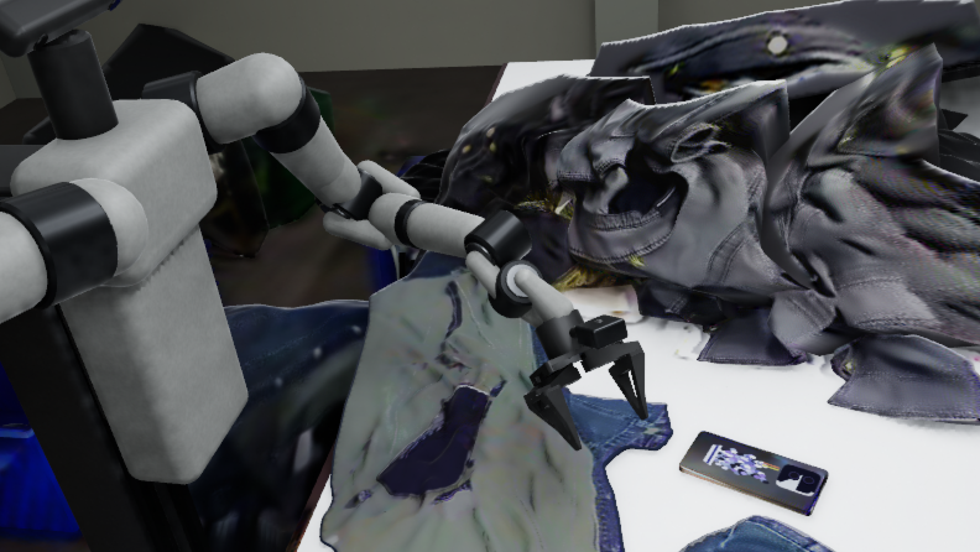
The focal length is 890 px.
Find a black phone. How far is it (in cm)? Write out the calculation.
Pixel: (730, 468)
Endpoints: (688, 450), (820, 494)
Size in pixels = sqrt((820 - 688)^2 + (494 - 450)^2) = 139 px
Actual size: about 16.1 cm
Depth = focal length * actual size / size in pixels = 890 * 16.1 / 139 = 103.1 cm
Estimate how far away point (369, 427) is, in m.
1.216
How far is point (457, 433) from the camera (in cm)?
116.1
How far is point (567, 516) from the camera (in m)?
1.053
